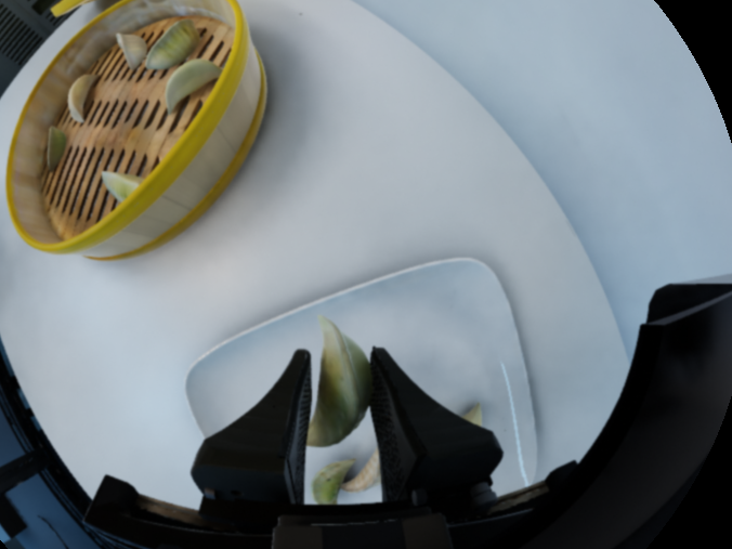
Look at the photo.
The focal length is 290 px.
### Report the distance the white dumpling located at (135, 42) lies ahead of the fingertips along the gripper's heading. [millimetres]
about 139 millimetres

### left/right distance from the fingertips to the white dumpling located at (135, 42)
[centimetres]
18.6 centimetres to the left

